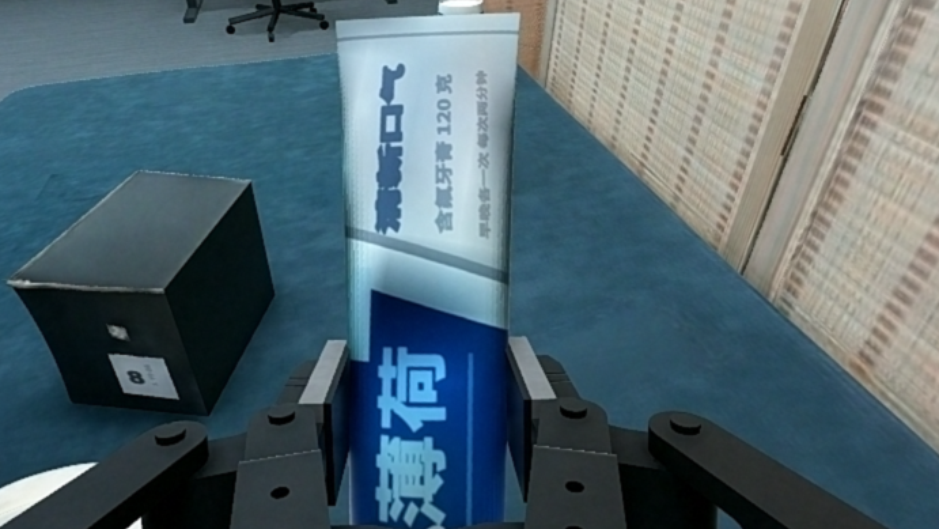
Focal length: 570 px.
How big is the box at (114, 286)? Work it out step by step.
Physical span ≈ 15.1 cm
Opposite edges: (11, 276), (270, 302)
Apparent span = √((270 - 11)² + (302 - 276)²) = 260 px
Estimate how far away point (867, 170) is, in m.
0.348
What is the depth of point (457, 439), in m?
0.128
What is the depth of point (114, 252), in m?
0.311
